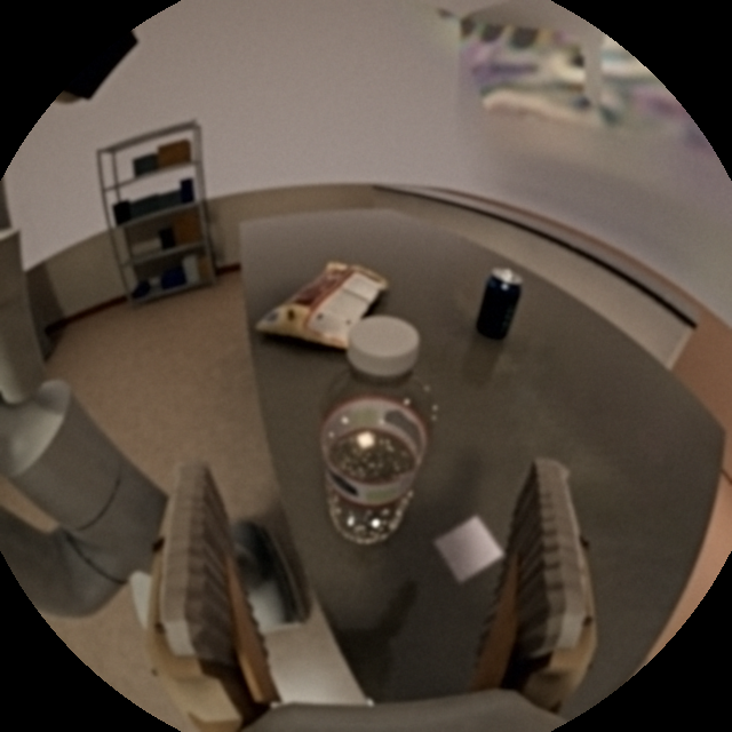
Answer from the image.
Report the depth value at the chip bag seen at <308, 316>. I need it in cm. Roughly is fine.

Measured from the camera, the chip bag seen at <308, 316> is 44 cm away.

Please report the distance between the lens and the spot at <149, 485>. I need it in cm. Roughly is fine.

The camera is separated from the spot at <149, 485> by 28 cm.

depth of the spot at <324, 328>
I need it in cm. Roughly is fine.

The z-distance from the camera to the spot at <324, 328> is 44 cm.

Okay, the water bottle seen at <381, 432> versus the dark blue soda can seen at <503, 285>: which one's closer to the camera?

Of the water bottle seen at <381, 432> and the dark blue soda can seen at <503, 285>, the lower depth value goes to the water bottle.

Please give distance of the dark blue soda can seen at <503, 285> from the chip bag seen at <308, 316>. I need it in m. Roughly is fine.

Between the dark blue soda can seen at <503, 285> and the chip bag seen at <308, 316>, the distance is 0.32 m.

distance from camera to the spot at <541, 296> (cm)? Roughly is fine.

The distance between the lens and the spot at <541, 296> is 69 cm.

